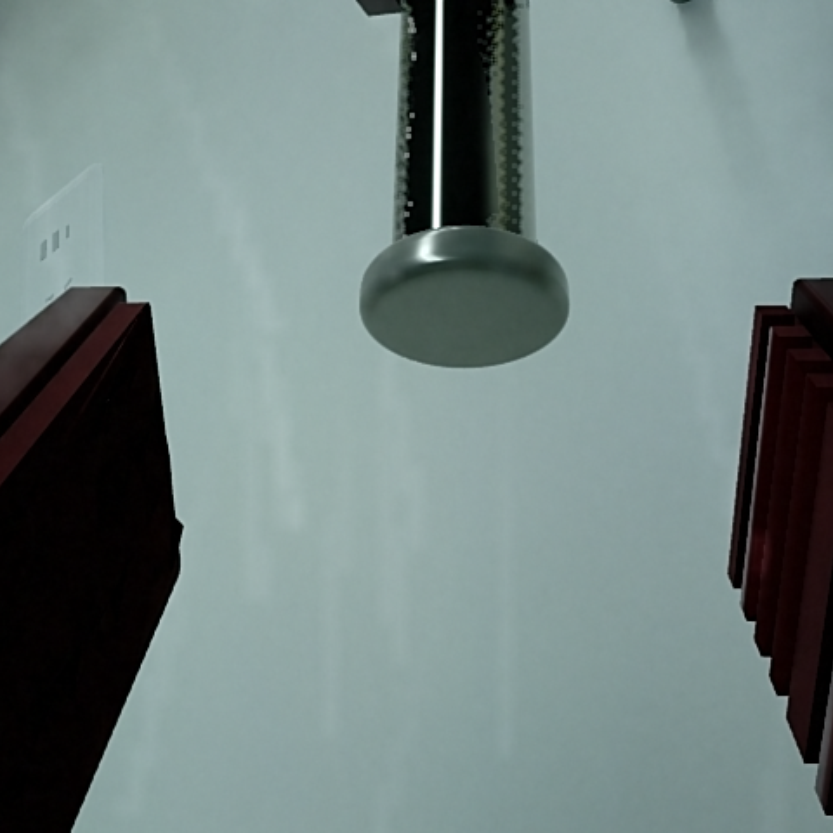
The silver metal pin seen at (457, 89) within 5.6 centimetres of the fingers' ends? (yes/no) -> yes
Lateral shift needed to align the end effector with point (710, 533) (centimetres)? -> Roughly 7.6 centimetres to the right.
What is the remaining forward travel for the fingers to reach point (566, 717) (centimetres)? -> 20.7 centimetres or so.
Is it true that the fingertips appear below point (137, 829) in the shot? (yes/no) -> No.
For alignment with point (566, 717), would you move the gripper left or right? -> Right, no doubt.
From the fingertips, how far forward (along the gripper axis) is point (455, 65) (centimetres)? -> Approximately 2.6 centimetres.
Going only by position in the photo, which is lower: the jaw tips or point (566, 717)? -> Point (566, 717) is lower in the photo.
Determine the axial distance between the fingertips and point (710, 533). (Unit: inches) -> 8.7 inches ahead.
